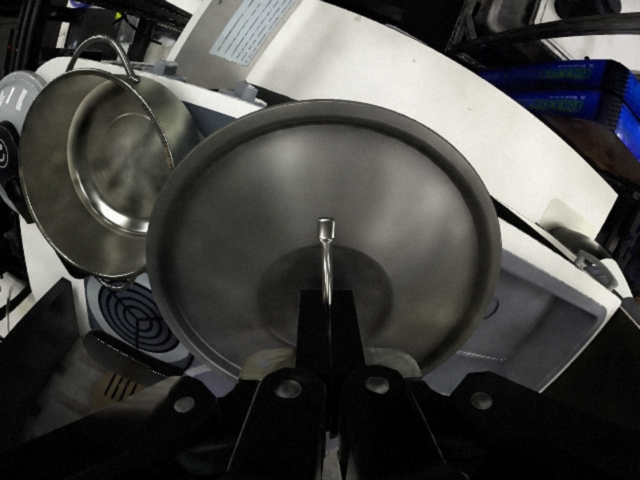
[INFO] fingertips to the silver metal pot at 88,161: 20.4 centimetres
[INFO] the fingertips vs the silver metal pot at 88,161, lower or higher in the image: lower
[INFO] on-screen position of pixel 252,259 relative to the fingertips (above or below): above
